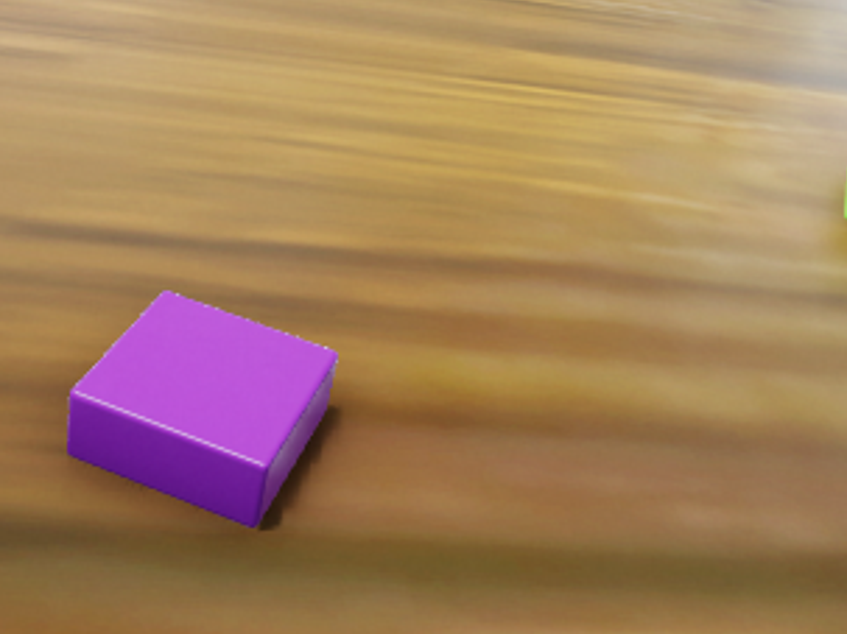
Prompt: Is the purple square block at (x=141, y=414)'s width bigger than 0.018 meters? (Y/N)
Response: Y

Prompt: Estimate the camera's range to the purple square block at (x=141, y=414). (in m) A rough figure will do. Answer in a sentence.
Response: The camera is separated from the purple square block at (x=141, y=414) by 0.14 meters.

